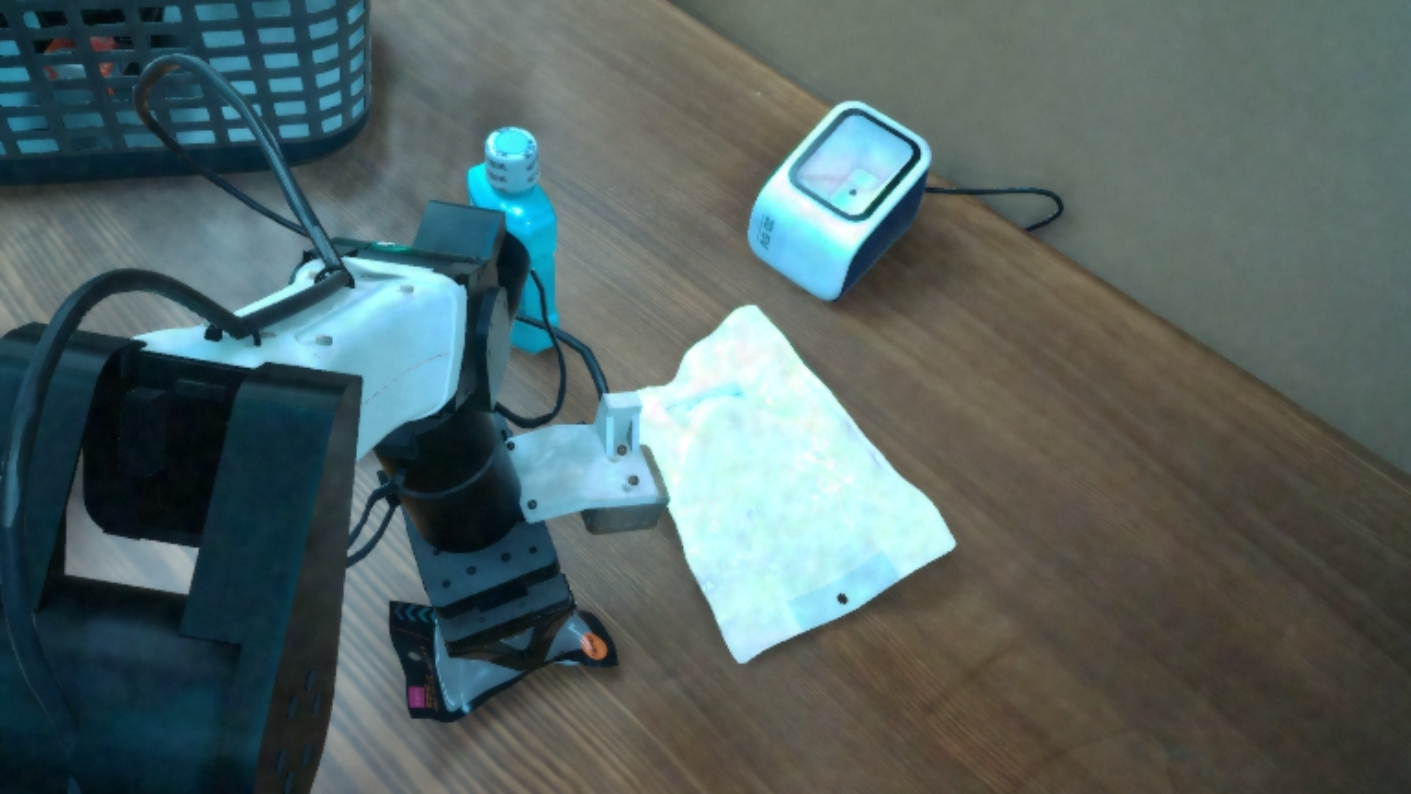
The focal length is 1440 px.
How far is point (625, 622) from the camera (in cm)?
87.4
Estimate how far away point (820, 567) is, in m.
0.897
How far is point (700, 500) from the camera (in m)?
0.900
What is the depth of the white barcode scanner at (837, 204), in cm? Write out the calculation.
Physical size ≈ 13.9 cm
Opposite edges: (781, 272), (905, 126)
Size in the image = √((905 − 781)² + (272 − 126)²) = 192 px
Depth = focal length × physical size ÷ size in the image = 1440 × 13.9 ÷ 192 = 104.2 cm
